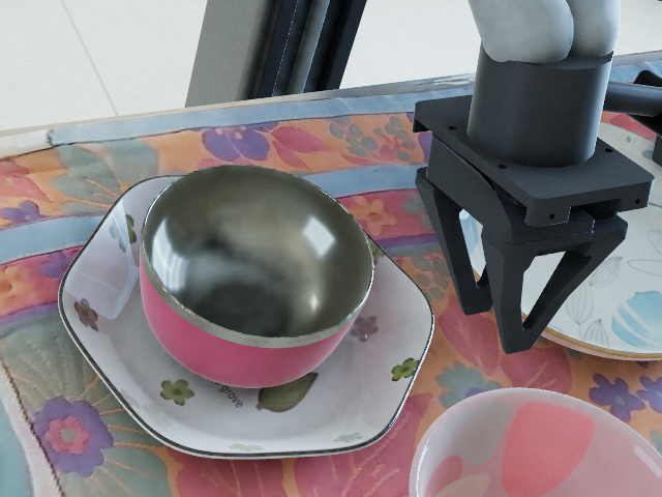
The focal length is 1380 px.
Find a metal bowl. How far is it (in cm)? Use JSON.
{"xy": [219, 307], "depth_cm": 74.5}
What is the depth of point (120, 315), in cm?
74.1
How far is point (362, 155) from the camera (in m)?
0.890
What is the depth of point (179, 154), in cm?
85.1
